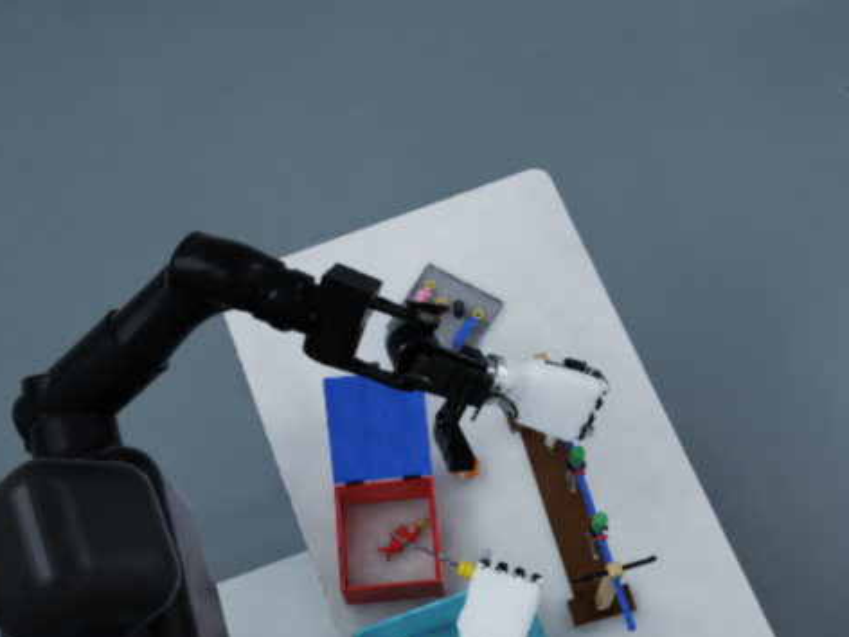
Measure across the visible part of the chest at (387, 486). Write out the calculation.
Actual span ≈ 13.0 cm
Endpoints: (334, 491), (433, 482)
Span in pixels = √((433 − 334)² + (491 − 482)²) = 99 px
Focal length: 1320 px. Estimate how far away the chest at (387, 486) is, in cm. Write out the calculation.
Distance from the camera = focal length × actual span ÷ span in pixels = 1320 × 13.0 ÷ 99 = 173.3 cm
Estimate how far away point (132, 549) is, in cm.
112.8
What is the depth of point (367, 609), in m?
1.751
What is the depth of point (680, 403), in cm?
262.1
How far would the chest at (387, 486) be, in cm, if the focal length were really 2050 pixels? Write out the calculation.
Distance from the camera = focal length × actual span ÷ span in pixels = 2050 × 13.0 ÷ 99 = 269.2 cm
